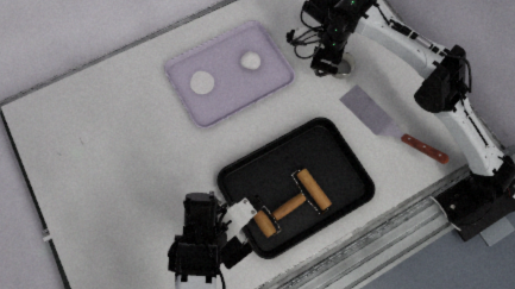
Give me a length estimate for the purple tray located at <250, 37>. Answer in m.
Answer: I make the purple tray located at <250, 37> about 0.31 meters.
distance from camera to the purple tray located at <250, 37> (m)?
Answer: Roughly 1.35 meters from the viewpoint.
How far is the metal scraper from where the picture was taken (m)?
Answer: Estimated at 1.28 meters.
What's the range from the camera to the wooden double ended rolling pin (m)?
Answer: 1.17 meters.
